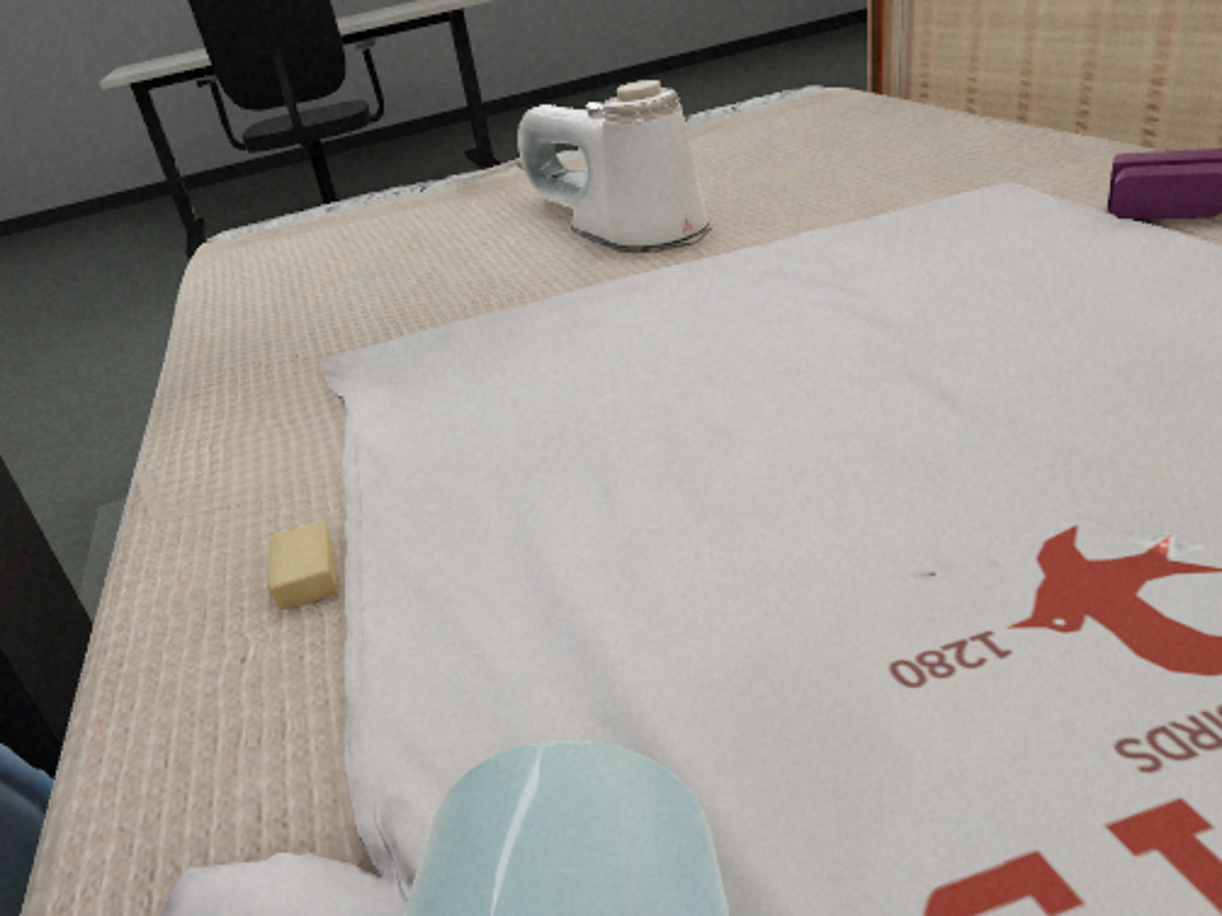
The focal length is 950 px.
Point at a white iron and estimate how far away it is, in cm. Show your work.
Pixel: (632, 149)
Opposite edges: (600, 104), (621, 252)
Size in pixels = √((621 − 600)² + (252 − 104)²) = 149 px
Real size ≈ 11.3 cm
Depth = focal length × real size / size in pixels = 950 × 11.3 / 149 = 72.0 cm
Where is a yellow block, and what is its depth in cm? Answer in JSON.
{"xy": [304, 547], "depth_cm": 39.7}
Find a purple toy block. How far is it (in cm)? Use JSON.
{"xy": [1191, 173], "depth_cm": 53.9}
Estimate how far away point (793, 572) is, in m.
0.342
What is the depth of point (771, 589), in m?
0.336
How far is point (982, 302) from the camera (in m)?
0.506
